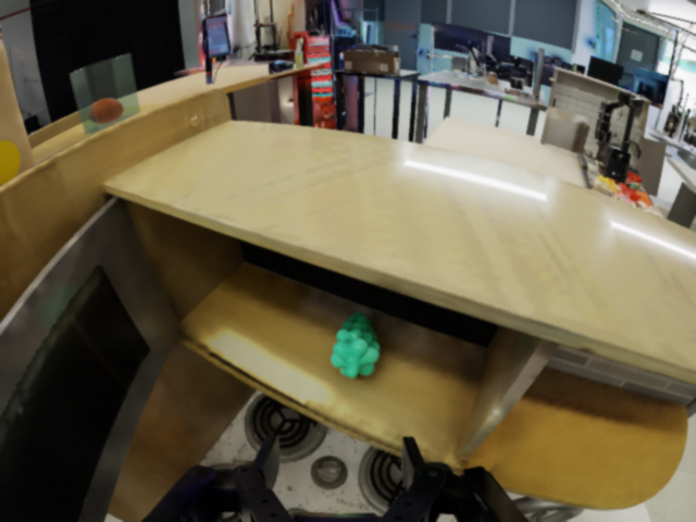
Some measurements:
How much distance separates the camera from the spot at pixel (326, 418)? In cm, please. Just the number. 25.4
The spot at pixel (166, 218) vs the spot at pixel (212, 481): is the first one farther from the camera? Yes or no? Yes
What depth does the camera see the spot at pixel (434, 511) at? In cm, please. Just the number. 11.7
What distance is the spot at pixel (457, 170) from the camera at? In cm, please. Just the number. 20.6
